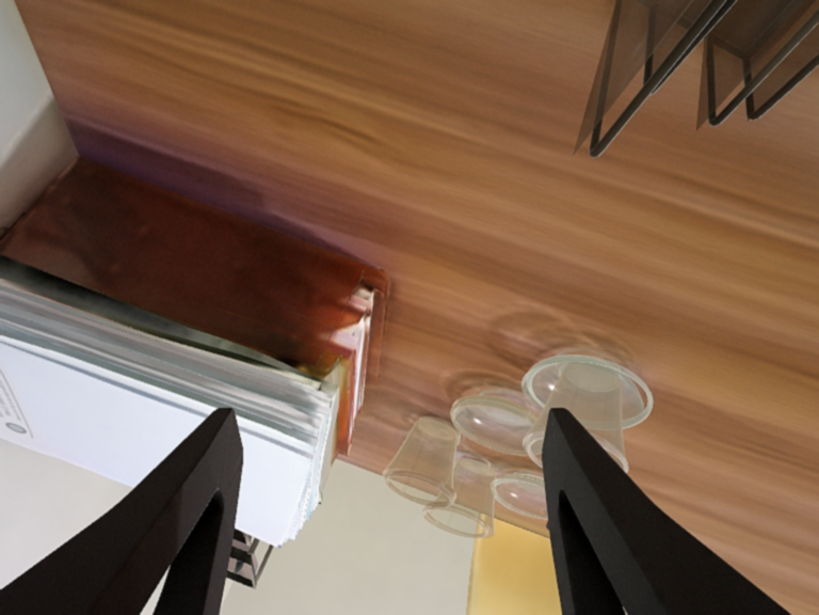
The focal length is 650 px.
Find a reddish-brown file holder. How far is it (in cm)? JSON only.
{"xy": [154, 248], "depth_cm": 59.5}
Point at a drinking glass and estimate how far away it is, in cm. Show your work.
Pixel: (469, 475)
Opposite edges: (458, 535), (460, 450)
Size in pixels = sqrt((460 - 458)^2 + (535 - 450)^2) = 85 px
Real size ≈ 11.4 cm
Distance from the camera = focal length * real size / size in pixels = 650 * 11.4 / 85 = 87.2 cm
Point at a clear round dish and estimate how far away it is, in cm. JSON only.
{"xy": [496, 415], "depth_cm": 75.9}
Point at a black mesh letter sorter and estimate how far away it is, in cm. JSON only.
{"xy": [735, 28], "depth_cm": 31.4}
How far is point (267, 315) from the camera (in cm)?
57.9
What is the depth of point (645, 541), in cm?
8.4
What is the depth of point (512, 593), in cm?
172.5
